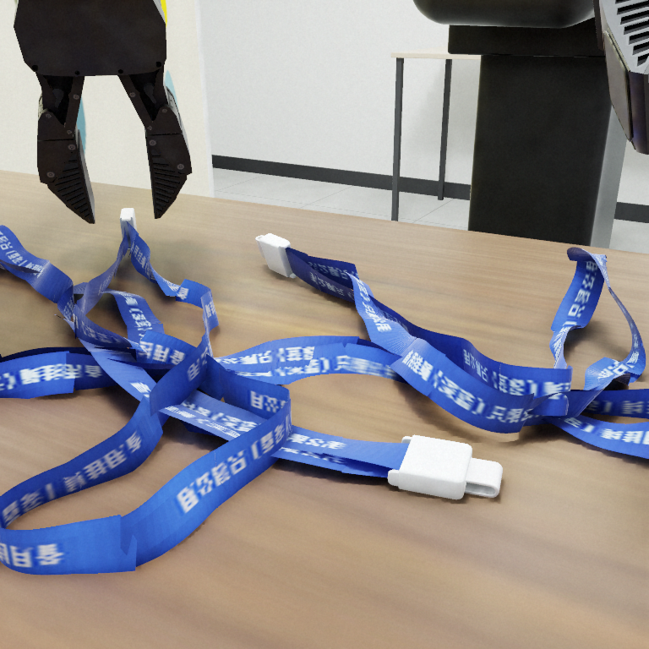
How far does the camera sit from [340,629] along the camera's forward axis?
0.204 m

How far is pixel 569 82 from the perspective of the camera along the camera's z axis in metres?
0.750

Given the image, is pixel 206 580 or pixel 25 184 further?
pixel 25 184

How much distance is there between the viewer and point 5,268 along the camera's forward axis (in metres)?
0.486

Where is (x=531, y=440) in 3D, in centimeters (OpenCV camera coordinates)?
(8.7, 4.9, 29.1)

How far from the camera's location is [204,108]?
128.3 cm

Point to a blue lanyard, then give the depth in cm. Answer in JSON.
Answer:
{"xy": [82, 548], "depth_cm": 22.5}

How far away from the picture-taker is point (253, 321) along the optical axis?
406 millimetres

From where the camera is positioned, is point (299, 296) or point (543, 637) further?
point (299, 296)

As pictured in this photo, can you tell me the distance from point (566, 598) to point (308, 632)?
0.261 feet

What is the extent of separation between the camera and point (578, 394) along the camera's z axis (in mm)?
289

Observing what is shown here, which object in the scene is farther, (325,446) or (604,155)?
(604,155)

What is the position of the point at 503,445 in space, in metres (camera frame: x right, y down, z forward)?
(0.074, 0.050, 0.288)

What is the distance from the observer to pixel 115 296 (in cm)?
41.0

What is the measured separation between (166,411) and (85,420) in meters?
0.043

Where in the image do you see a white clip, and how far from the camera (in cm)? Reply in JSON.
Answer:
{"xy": [438, 461], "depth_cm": 26.2}

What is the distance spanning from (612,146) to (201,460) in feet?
2.347

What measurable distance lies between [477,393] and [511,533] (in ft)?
0.203

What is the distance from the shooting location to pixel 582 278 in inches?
15.54
